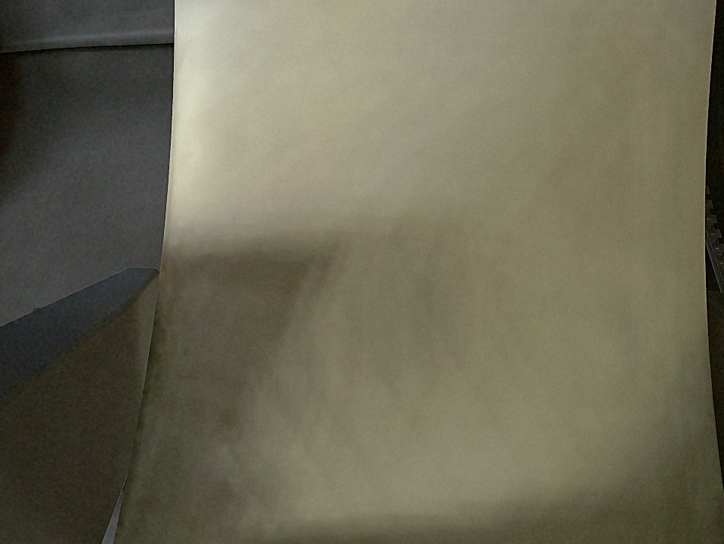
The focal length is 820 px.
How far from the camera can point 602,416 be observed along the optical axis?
0.295 feet

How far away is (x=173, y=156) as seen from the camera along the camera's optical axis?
3.88 inches

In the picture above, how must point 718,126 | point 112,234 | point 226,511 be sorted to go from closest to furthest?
point 226,511 < point 718,126 < point 112,234

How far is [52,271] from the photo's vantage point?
0.655ft

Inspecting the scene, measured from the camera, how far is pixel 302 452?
0.088 metres

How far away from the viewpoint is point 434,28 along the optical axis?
0.322 ft

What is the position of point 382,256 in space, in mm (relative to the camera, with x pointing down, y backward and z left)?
(-2, -93, -2)

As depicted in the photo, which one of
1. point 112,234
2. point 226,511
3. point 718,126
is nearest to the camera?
point 226,511

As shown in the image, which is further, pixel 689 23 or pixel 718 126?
pixel 718 126

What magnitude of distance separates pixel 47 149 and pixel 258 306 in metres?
0.140

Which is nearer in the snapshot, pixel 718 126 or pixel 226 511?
pixel 226 511

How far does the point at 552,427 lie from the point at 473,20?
0.049 meters

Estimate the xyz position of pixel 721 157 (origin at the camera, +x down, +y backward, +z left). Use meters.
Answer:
(-0.022, -0.156, -0.068)

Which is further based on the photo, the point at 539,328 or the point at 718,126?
the point at 718,126

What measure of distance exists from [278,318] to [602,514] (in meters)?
0.041

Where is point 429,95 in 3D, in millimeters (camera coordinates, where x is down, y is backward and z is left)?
(-21, -97, -8)

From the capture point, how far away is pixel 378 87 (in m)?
0.097

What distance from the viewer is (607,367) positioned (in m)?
0.091

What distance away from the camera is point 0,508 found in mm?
68

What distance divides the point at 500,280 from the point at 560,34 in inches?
1.23

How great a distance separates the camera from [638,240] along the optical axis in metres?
0.094
